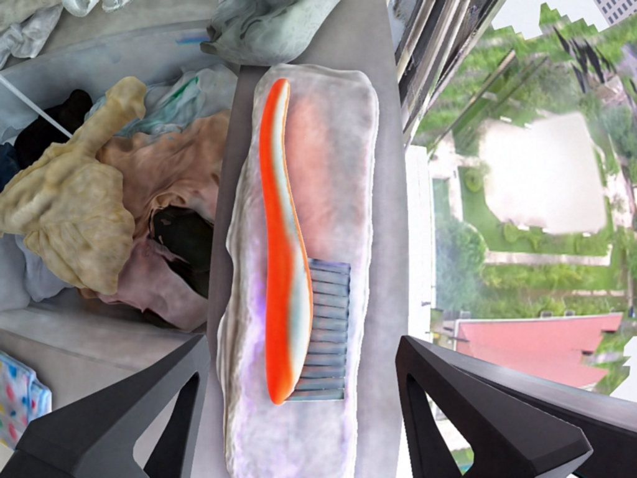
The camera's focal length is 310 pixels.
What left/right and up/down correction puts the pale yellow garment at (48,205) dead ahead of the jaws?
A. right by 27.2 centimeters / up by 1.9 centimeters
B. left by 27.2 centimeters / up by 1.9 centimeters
B. left by 27.2 centimeters / up by 1.9 centimeters
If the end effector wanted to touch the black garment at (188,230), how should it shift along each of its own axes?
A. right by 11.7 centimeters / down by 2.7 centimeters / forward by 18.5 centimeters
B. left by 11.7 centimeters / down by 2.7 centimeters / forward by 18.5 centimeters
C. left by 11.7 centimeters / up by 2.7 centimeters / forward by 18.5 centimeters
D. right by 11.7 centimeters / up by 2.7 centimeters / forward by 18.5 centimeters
B. left by 11.7 centimeters / down by 2.7 centimeters / forward by 18.5 centimeters
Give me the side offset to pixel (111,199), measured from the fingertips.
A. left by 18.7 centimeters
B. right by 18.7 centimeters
A. left by 18.7 centimeters
